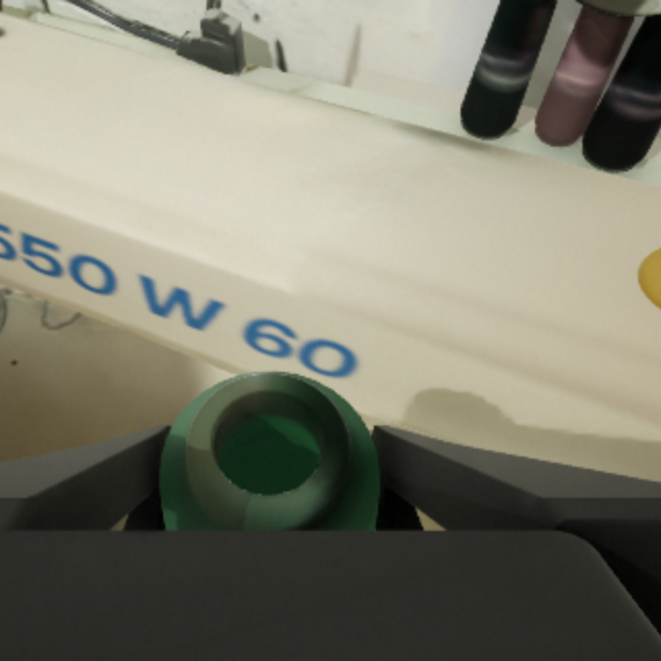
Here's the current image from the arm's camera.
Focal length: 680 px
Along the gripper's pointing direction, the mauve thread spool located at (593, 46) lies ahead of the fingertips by 35.5 centimeters.
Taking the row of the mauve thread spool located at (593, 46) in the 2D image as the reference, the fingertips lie below it.
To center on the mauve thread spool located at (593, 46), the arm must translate right.
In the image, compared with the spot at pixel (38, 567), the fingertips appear higher.
